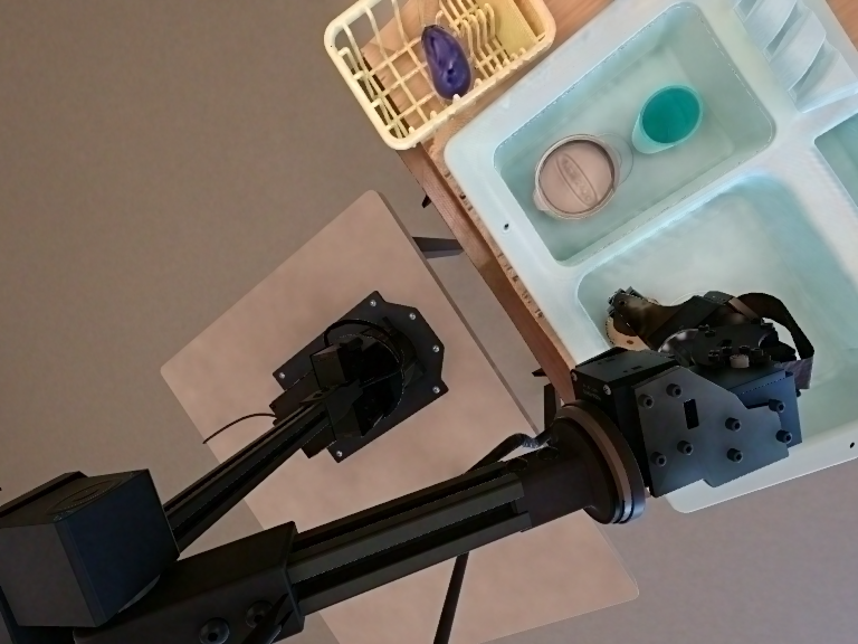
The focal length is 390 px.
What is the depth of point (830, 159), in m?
0.30
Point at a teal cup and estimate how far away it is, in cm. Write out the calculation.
Location: (669, 107)
Endpoints: (653, 94), (678, 143)
Size in the image = sqrt((678 - 653)**2 + (143 - 94)**2) = 55 px
Real size ~ 4.1 cm
Depth = focal length * real size / size in the image = 390 * 4.1 / 55 = 29.1 cm
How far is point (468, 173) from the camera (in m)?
0.34
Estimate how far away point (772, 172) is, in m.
0.28
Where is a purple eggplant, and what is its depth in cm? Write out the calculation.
Location: (439, 57)
Endpoints: (428, 66), (465, 55)
Size in the image = sqrt((465 - 428)**2 + (66 - 55)**2) = 39 px
Real size ~ 3.7 cm
Depth = focal length * real size / size in the image = 390 * 3.7 / 39 = 37.0 cm
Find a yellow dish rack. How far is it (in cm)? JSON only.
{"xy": [526, 37], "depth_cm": 34.3}
